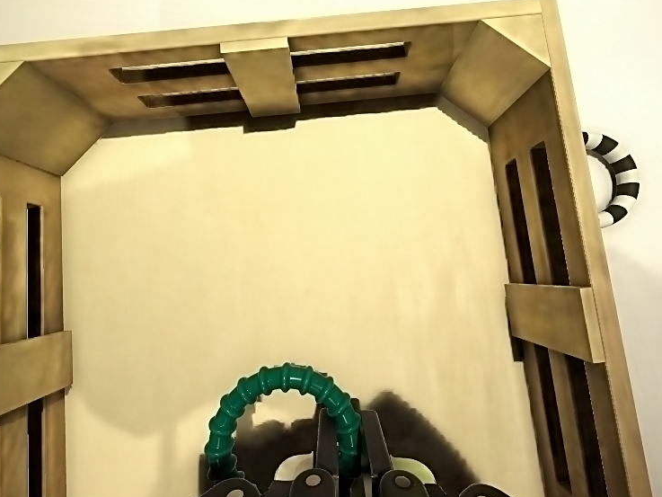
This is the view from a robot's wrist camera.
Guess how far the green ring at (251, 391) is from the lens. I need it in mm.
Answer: 109 mm
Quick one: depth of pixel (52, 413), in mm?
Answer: 151 mm
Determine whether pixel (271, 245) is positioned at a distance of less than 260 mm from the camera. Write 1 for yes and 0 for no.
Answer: 1
